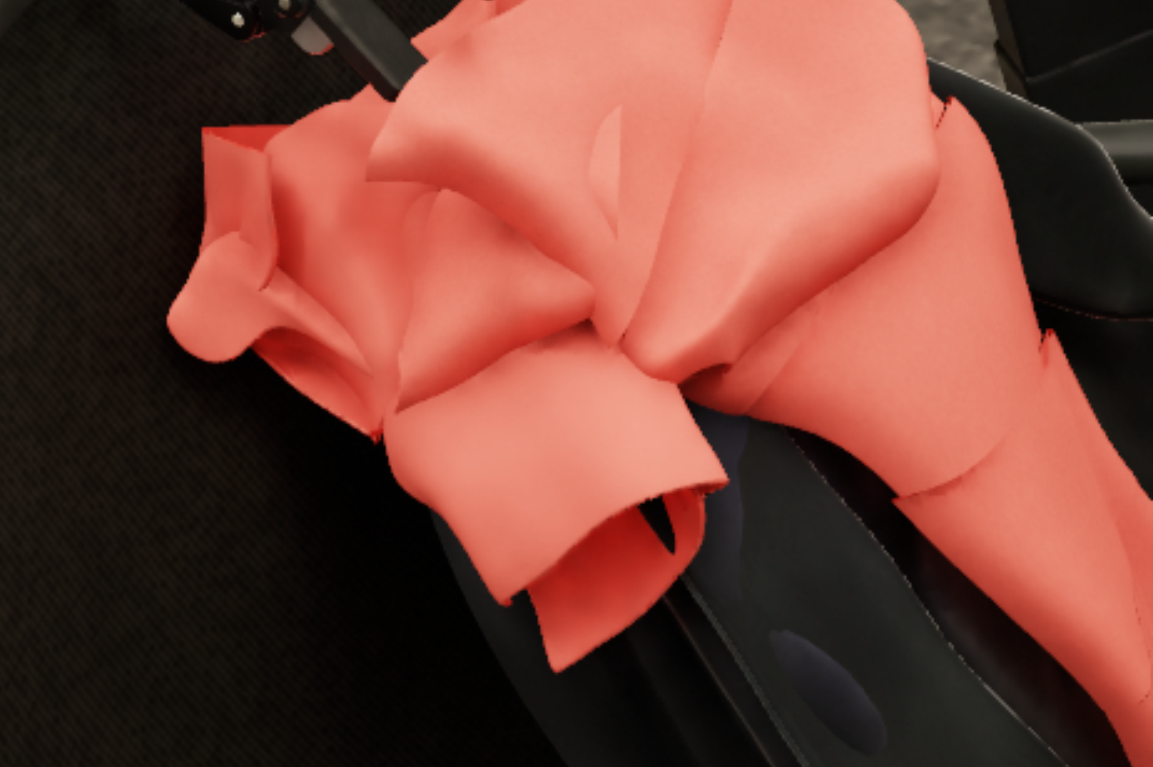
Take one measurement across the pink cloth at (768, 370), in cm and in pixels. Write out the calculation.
Real size ≈ 21.6 cm
Endpoints: (541, 632), (978, 129)
Size in the image = √((978 - 541)² + (632 - 129)²) = 666 px
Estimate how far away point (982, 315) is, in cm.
76.6
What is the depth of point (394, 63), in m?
0.76
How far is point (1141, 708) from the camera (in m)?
0.74
